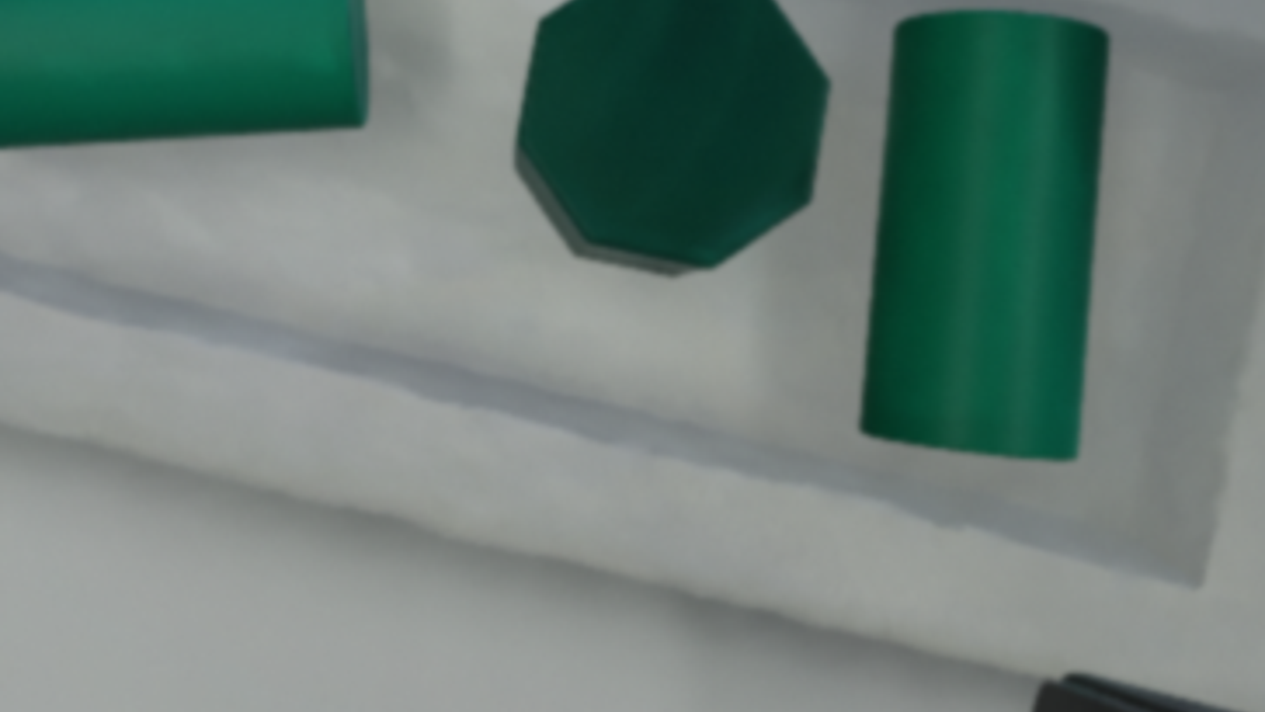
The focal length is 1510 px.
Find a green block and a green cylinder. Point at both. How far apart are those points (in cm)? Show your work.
Green block: pixel (675, 171), depth: about 18.9 cm
Green cylinder: pixel (203, 67), depth: about 20.3 cm
Difference across the image: about 6.3 cm
Depth difference = 20.3 - 18.9 = 1.4 cm
Straight-line distance = sqrt(difference across the image^2 + depth difference^2) = sqrt(6.3^2 + 1.4^2) = 6.5 cm
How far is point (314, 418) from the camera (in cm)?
21.0
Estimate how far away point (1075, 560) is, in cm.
20.9
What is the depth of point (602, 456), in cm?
21.1
